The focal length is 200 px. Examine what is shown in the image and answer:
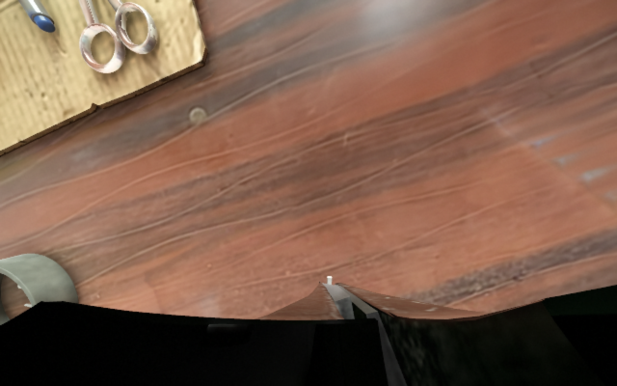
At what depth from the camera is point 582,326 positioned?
2.0 cm

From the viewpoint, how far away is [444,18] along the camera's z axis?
0.354 feet

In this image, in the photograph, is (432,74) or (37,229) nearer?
(432,74)

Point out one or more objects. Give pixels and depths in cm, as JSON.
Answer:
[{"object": "pen", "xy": [34, 7], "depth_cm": 11.6}, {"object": "silver scissors", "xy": [90, 34], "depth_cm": 11.9}]

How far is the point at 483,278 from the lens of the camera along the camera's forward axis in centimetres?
11.6

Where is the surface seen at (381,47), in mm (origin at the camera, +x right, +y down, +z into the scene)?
(42, -83, 112)

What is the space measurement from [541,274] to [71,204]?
304mm

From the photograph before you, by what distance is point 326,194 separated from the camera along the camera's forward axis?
0.396 ft

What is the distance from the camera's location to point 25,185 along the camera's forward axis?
5.51 inches

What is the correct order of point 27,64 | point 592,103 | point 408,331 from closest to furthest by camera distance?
point 408,331 < point 592,103 < point 27,64

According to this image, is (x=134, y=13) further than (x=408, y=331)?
Yes

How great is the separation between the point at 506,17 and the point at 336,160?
11.7cm

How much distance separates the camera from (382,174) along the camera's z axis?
0.383 feet

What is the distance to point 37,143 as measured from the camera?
137 mm

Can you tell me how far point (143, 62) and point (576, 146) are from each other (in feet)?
0.834

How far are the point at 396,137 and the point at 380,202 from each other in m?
0.039

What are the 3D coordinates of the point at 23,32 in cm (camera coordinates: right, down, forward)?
(-18.5, -10.4, 12.7)

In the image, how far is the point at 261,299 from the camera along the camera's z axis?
5.10 inches
